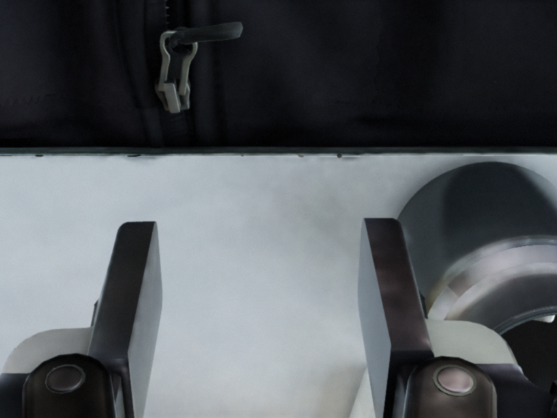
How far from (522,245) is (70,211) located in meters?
0.133

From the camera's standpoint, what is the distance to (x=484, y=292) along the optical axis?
0.640 ft

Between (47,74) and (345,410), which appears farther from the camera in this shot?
(345,410)

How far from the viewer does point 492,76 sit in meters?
0.229

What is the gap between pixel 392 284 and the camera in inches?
5.08

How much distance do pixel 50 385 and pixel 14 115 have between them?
15.1 centimetres

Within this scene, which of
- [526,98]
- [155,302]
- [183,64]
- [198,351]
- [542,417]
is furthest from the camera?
[198,351]

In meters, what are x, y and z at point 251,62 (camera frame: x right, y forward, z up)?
(-0.008, 0.229, 0.042)

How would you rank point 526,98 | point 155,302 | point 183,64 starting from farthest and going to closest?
point 526,98
point 183,64
point 155,302

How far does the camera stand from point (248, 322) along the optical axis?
26.6cm

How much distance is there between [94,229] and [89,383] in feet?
0.478

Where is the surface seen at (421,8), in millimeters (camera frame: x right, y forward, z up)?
(40, 221, 55)

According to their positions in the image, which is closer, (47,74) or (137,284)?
(137,284)

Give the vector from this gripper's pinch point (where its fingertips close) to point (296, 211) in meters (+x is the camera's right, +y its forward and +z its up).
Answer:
(0.009, 0.093, 0.009)

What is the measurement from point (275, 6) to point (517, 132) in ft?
0.281

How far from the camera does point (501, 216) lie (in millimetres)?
207

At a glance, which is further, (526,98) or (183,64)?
(526,98)

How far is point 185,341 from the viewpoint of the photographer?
26.9 centimetres

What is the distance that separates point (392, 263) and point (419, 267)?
8.4 centimetres

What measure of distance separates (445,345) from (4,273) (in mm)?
175

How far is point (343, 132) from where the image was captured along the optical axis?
24.6 cm

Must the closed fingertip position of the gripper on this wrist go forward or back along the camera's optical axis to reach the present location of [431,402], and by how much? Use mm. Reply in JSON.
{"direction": "back", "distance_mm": 48}

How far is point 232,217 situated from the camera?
247mm

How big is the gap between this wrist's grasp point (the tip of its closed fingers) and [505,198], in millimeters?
90

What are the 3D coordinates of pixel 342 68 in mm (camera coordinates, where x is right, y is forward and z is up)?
(19, 238, 42)

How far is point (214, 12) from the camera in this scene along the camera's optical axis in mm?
219

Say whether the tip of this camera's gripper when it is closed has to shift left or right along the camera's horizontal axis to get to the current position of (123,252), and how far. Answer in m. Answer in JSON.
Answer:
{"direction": "left", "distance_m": 0.023}
